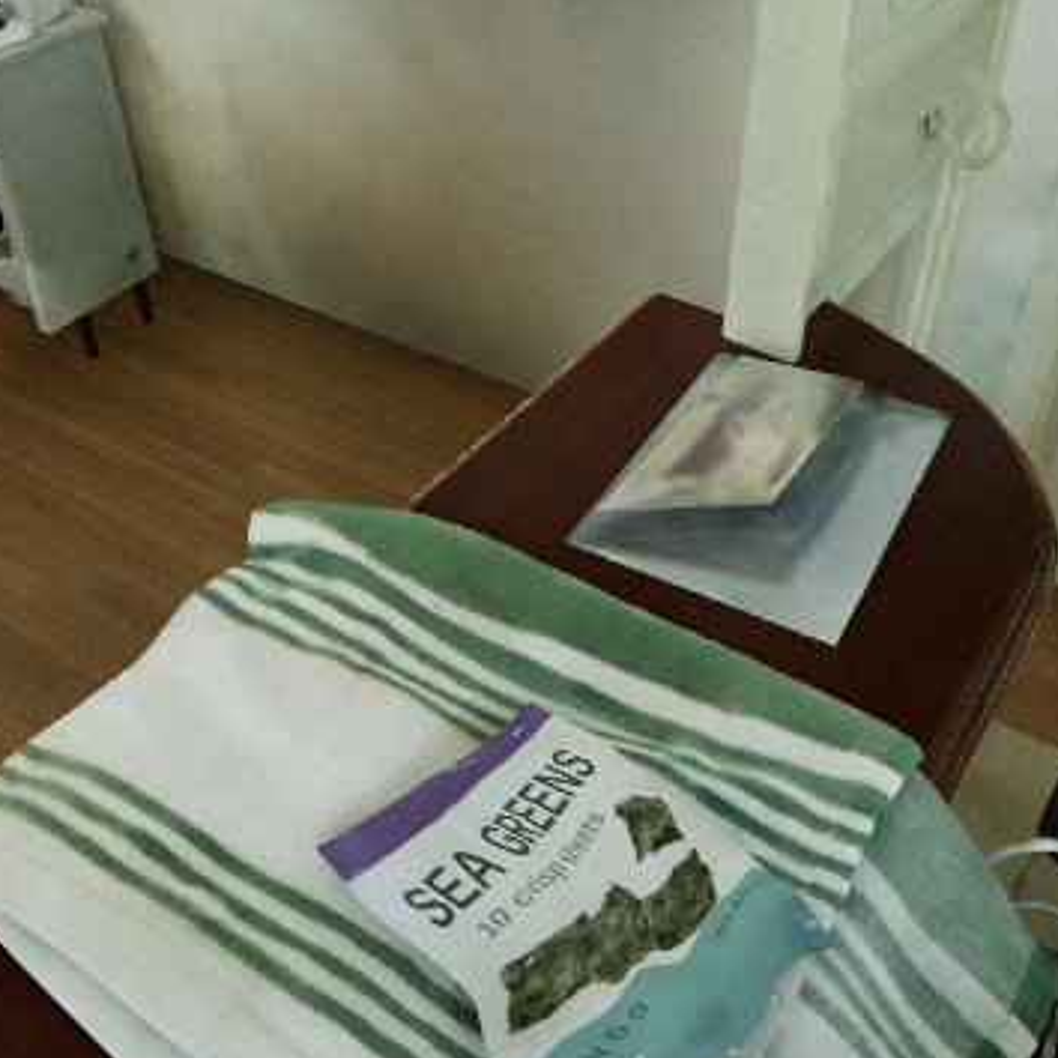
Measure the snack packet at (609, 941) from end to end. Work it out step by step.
Real size: about 12.3 cm
Endpoints: (439, 771), (725, 1057)
Size in the image = sqrt((725 - 439)^2 + (1057 - 771)^2) = 404 px
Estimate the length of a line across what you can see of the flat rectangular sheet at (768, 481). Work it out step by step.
Real size: about 12.7 cm
Endpoints: (649, 436), (893, 530)
Size in the image = sqrt((893 - 649)^2 + (530 - 436)^2) = 261 px
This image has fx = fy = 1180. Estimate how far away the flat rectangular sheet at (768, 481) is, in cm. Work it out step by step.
Distance = focal length * real size / size in the image = 1180 * 12.7 / 261 = 57.4 cm
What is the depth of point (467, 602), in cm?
48.6
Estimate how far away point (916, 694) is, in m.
0.467
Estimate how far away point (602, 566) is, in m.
0.520
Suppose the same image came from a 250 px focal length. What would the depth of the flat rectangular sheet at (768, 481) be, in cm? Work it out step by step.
Distance = focal length * real size / size in the image = 250 * 12.7 / 261 = 12.2 cm
